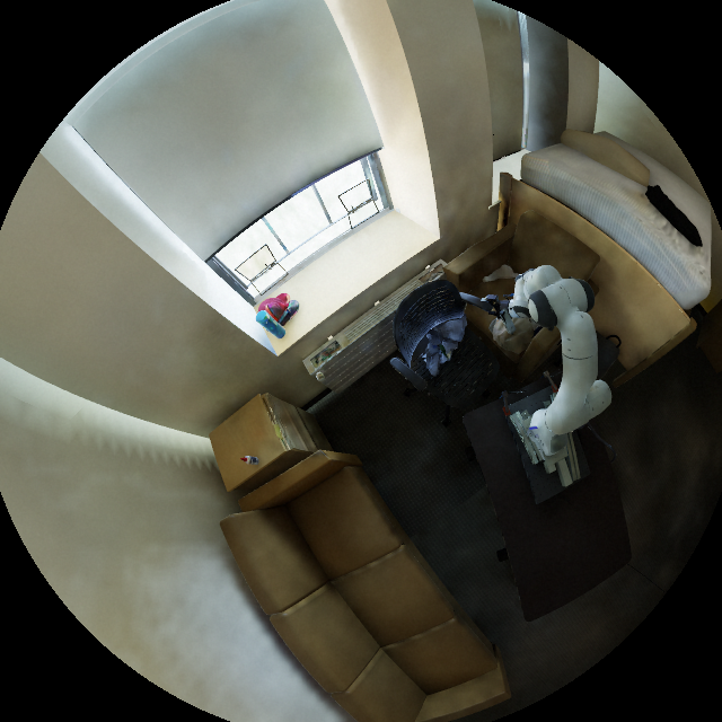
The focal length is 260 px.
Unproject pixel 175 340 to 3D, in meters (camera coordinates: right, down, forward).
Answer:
(-0.854, -0.096, 1.007)

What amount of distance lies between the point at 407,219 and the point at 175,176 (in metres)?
1.46

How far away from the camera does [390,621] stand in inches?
38.53

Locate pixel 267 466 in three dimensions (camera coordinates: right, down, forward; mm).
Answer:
(-522, 592, 1341)

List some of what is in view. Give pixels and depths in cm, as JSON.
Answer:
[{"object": "black chair", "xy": [405, 340], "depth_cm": 130.2}]

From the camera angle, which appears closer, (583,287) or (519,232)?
(583,287)

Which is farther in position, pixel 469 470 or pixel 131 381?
pixel 469 470

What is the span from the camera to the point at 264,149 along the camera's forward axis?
0.92 m

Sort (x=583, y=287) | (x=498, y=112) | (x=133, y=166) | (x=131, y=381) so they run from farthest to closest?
(x=498, y=112), (x=131, y=381), (x=133, y=166), (x=583, y=287)

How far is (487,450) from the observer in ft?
3.25

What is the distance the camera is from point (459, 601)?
1.22m

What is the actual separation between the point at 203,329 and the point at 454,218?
155.3 cm

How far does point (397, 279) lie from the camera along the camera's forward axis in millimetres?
1592

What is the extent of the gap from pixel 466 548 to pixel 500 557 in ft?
0.85

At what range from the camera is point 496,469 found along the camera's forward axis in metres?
0.95

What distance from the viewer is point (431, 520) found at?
155.2cm

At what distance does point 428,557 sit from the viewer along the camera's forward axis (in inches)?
56.81

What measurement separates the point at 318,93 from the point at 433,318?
53.60 inches
